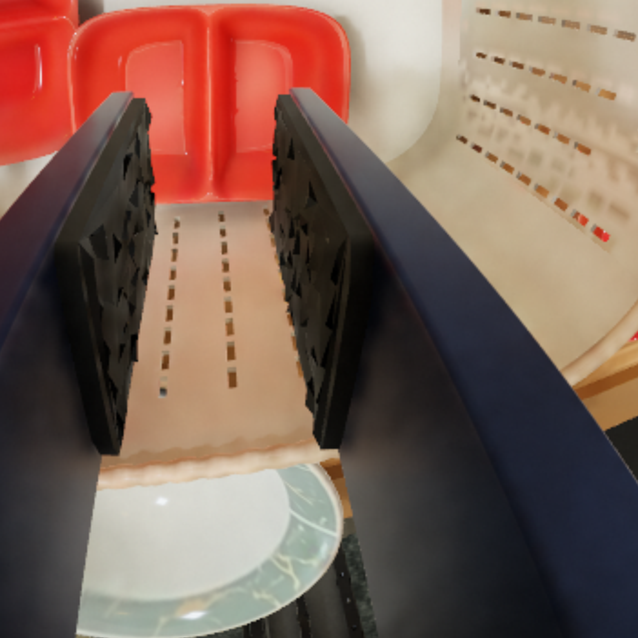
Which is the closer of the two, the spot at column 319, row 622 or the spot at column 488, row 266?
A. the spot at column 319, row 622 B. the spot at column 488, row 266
B
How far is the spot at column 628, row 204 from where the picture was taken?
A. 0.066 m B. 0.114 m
B
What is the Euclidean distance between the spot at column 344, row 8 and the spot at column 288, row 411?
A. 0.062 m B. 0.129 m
B
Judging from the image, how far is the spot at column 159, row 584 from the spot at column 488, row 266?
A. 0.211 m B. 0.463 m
A
